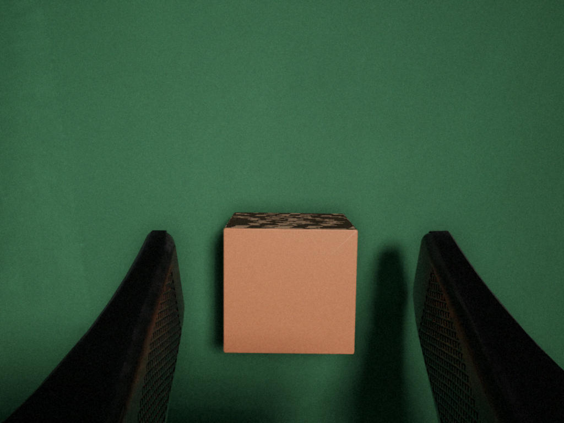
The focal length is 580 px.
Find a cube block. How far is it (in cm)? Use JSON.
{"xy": [298, 263], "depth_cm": 13.2}
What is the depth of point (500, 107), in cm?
15.7
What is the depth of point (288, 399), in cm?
16.7
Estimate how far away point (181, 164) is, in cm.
15.9
